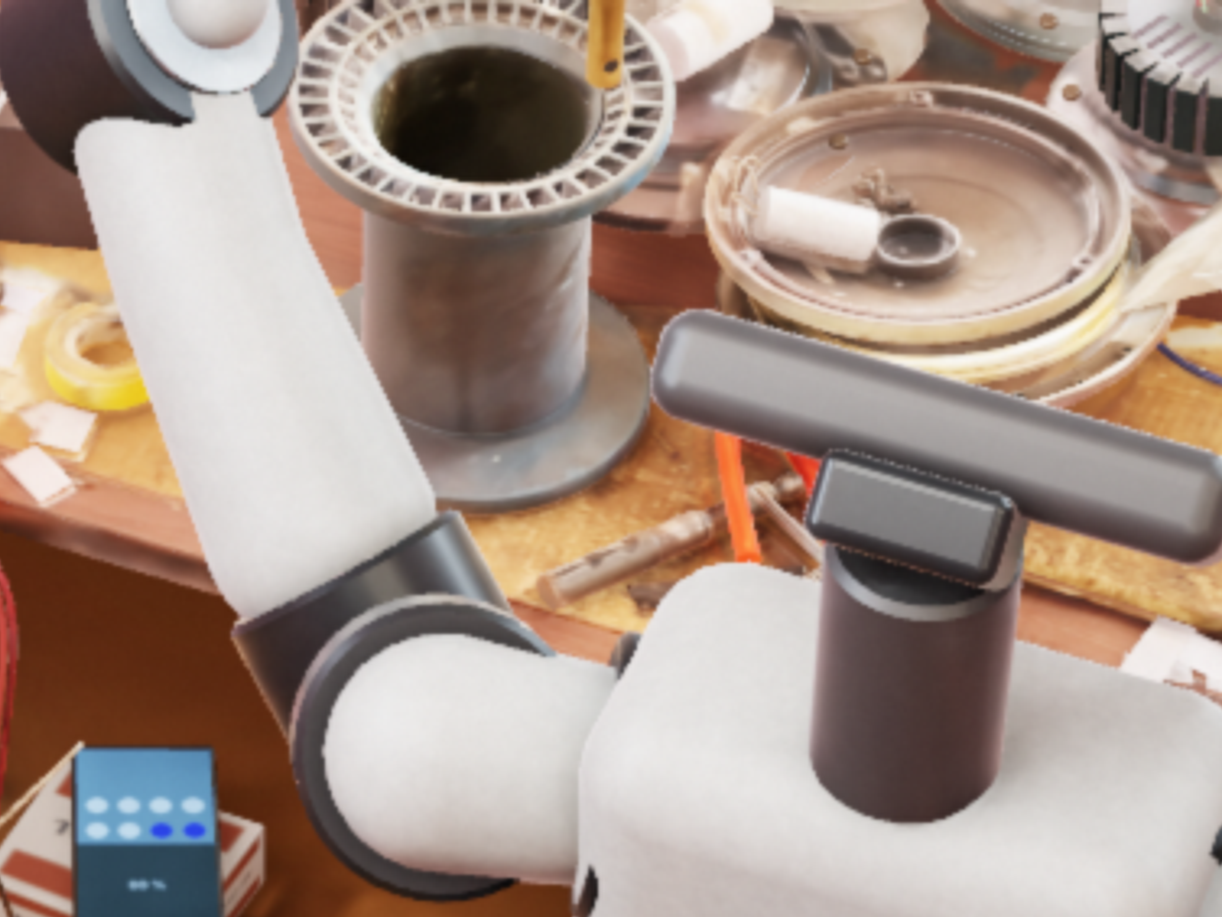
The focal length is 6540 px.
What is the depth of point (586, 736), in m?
2.062
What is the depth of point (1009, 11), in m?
3.001
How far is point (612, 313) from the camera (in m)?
2.899
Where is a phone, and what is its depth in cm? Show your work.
Location: (167, 873)
Opposite edges: (71, 843), (220, 843)
Size in pixels = 220 − 71 = 149 px
Real size ≈ 7.0 cm
Distance = focal length × real size ÷ size in pixels = 6540 × 7.0 ÷ 149 = 307.2 cm
